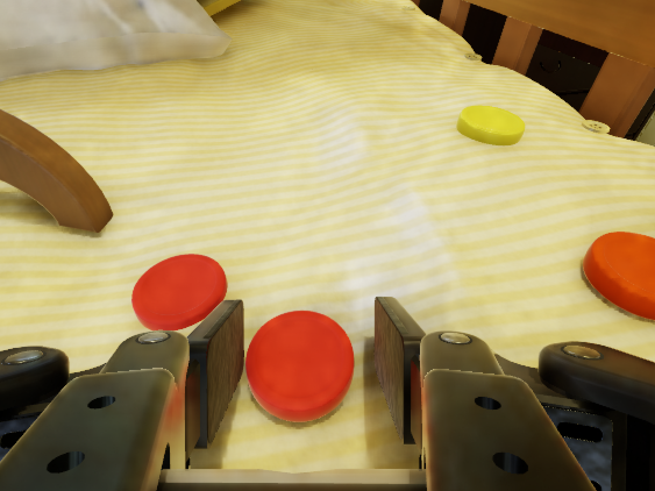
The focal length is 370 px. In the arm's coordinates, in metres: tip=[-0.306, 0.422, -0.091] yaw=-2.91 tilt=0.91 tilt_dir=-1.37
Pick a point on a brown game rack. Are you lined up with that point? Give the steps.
Brown game rack: at (70, 185)
Where the gripper would land if it went straight down: (308, 336)
Error right in the image ≈ -0.097 m
Error up in the image ≈ 0.058 m
Image right, in the arm's axes = (cos(yaw), sin(yaw)) = (cos(-2.91), sin(-2.91)) = (-0.973, -0.230)
Image up, in the arm's axes = (-sin(yaw), cos(yaw)) = (0.230, -0.973)
Move = error right × image right + error up × image up = -0.097 × (-0.973, -0.230) + 0.058 × (0.230, -0.973) = (0.108, -0.034) m
New position = tip + move = (-0.306, 0.422) + (0.108, -0.034) = (-0.198, 0.388) m
Distance to move = √(0.108² + (-0.034)²) = 0.113 m
Lined up (within 0.02 m)? 0.113 ≥ 0.02, so no
